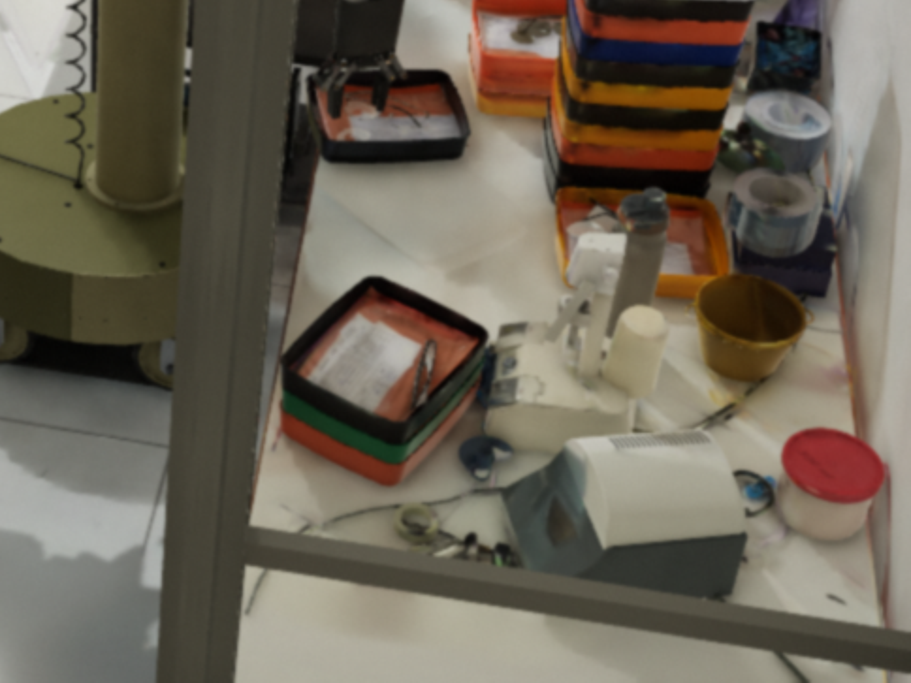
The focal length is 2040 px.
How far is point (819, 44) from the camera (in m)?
3.13
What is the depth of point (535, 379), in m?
2.52
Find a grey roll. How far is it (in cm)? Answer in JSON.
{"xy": [808, 140], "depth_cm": 296.8}
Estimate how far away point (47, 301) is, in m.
3.64
